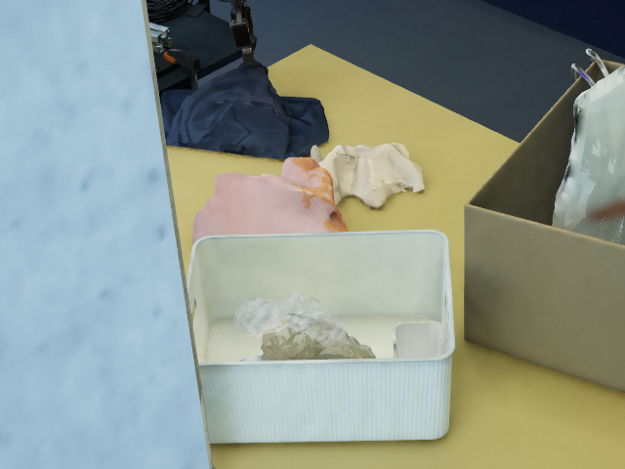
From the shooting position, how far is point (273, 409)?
2.23 metres

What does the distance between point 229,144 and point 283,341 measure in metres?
0.74

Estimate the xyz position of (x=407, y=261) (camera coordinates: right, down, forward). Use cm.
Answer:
(14.4, 4.1, 242.4)

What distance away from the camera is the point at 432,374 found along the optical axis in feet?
7.16

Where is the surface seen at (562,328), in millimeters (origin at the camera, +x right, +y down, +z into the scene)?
(360, 136, 2310)

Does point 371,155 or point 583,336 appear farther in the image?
point 371,155

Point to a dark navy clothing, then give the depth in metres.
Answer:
[270, 120], 2.893 metres

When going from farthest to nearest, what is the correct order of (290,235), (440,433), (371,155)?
(371,155)
(290,235)
(440,433)

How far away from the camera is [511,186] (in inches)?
94.45

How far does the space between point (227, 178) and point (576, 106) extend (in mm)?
663

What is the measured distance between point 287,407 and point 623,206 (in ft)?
1.83

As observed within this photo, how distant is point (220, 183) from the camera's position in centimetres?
262.9

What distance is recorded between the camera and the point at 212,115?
2.92m

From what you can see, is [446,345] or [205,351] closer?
[446,345]

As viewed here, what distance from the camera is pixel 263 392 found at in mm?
2215

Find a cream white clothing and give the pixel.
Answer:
(361, 166)

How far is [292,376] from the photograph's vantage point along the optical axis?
7.202 feet

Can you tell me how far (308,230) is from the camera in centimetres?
259.7

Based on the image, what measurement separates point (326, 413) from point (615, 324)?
424mm
